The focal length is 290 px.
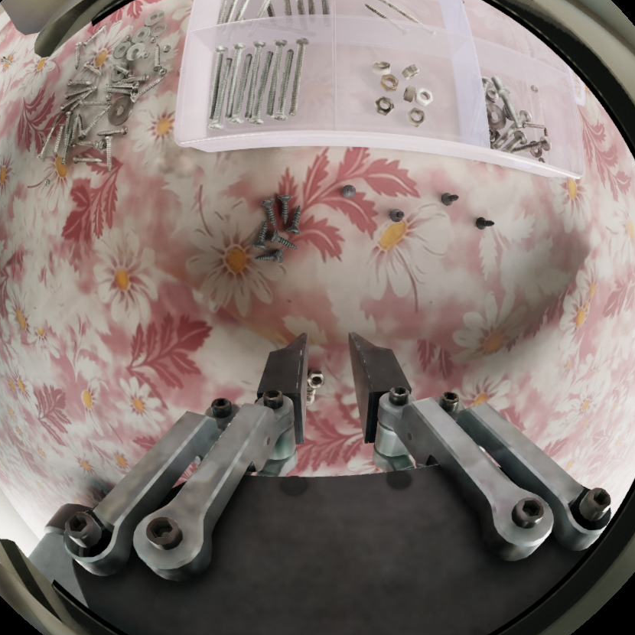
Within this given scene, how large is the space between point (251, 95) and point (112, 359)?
0.212 metres

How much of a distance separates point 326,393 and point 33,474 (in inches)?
19.65

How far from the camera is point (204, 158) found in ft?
0.492

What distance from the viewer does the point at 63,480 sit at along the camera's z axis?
0.250 metres

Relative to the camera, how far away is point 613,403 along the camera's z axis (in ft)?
0.690

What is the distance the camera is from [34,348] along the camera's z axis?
191 mm

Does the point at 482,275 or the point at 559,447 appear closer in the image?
the point at 482,275

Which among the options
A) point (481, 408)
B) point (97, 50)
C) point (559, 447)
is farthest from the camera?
point (559, 447)

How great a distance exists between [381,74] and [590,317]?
252mm

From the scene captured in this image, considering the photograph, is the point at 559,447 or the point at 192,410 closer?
the point at 192,410

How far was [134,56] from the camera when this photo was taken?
120mm

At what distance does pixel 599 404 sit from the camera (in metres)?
0.209

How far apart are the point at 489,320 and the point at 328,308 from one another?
112mm

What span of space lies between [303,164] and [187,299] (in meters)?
0.110

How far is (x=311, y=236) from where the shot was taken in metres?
0.165

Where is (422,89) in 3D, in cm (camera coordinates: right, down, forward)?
(6.4, -13.4, 12.9)

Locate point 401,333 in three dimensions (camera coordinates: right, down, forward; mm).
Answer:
(53, 11, 182)

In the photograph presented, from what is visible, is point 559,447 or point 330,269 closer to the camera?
point 330,269

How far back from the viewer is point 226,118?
0.456ft

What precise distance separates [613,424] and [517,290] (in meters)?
0.292

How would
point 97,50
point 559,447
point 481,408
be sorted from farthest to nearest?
point 559,447 → point 97,50 → point 481,408

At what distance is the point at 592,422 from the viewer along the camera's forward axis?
0.216 meters

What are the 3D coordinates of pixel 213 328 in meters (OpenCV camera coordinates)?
(-0.067, 0.008, 0.181)
